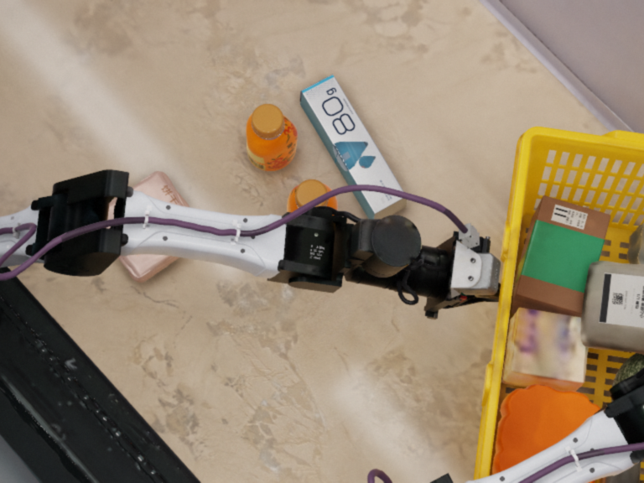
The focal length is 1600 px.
Quick sanity check: the orange bottle seen at x=271, y=153 more than 0.8 m out from the camera? True or false?

true

What's the camera's distance to the point at x=538, y=54?

2.14 m

Roughly how far is the orange bottle seen at x=271, y=153 from the point at x=210, y=90 in the actual scene?

0.15 m

